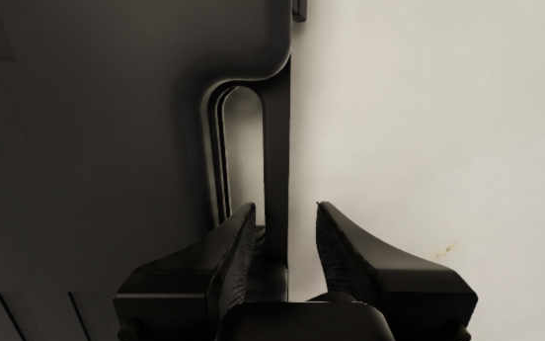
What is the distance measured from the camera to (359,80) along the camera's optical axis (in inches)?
5.44

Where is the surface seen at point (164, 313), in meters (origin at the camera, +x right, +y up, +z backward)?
(-0.023, -0.031, -0.052)

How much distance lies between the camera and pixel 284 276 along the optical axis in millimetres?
134

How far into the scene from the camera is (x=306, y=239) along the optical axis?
181mm

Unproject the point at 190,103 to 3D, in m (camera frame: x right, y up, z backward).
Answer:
(-0.033, 0.027, -0.093)

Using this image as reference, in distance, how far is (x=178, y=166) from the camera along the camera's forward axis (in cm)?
9.9

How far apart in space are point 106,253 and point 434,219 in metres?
0.214

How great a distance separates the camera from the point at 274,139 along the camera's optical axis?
11.4 cm

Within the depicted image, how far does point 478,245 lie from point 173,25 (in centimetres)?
25.2

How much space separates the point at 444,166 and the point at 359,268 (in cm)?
14.1

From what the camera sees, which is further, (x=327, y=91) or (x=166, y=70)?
(x=327, y=91)

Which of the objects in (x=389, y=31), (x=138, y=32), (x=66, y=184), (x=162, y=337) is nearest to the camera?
(x=162, y=337)

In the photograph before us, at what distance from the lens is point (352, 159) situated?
0.514ft

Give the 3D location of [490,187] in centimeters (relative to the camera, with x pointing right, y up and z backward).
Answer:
(16.0, -1.2, -16.2)

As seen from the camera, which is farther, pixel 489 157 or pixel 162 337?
pixel 489 157

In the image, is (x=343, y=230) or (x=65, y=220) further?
(x=65, y=220)

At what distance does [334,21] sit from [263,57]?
7.3cm

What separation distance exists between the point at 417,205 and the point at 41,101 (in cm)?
21.8

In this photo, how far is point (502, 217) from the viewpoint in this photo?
0.171m

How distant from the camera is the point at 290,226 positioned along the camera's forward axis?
0.582ft

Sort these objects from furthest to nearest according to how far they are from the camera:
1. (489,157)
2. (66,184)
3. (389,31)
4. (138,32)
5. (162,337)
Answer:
1. (489,157)
2. (389,31)
3. (66,184)
4. (138,32)
5. (162,337)

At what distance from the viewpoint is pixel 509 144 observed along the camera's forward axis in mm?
151
